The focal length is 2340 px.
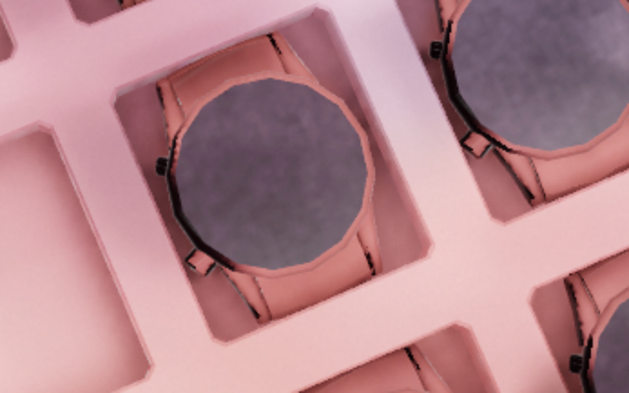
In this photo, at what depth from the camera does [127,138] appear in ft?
1.57

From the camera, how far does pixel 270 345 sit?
18.36 inches

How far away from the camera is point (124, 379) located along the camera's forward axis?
475 millimetres

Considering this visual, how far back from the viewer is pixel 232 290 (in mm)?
479

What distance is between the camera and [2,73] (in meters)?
0.47

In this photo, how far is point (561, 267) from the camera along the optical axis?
47.3 cm

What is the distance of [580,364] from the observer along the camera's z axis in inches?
18.74

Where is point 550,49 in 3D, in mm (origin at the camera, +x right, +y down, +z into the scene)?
(48, -30, 478)

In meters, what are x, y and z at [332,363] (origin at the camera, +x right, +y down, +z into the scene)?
(0.004, 0.033, 0.467)

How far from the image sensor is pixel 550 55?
1.567 feet

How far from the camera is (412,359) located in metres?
0.47

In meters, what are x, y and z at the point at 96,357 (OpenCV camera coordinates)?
(-0.044, 0.033, 0.475)
